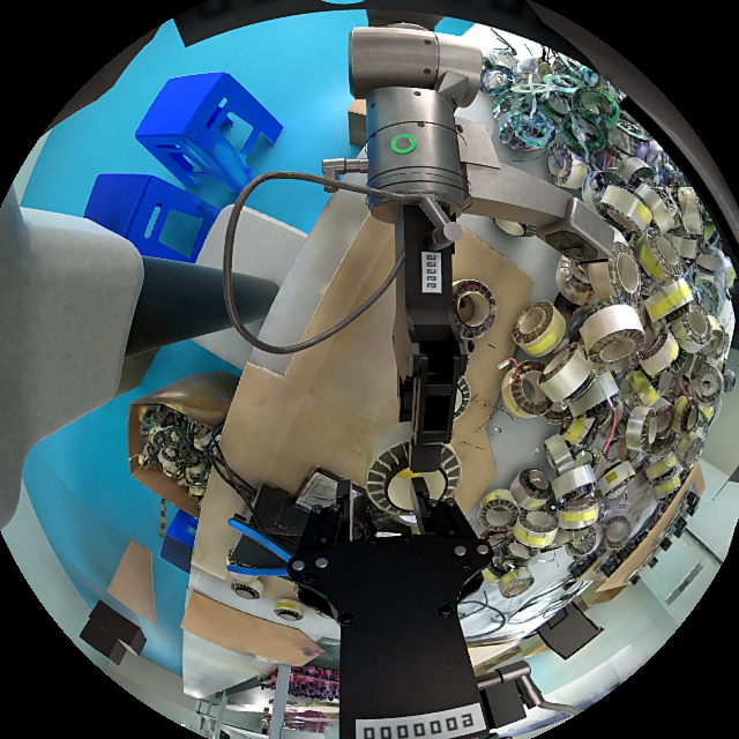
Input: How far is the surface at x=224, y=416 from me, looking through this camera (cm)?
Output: 78.8
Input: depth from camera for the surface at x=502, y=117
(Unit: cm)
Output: 22.2
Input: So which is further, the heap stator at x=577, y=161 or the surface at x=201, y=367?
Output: surface at x=201, y=367
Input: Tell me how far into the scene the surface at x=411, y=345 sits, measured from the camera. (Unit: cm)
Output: 12.2
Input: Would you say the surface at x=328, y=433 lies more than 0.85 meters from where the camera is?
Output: No
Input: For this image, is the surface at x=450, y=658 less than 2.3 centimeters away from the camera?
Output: No
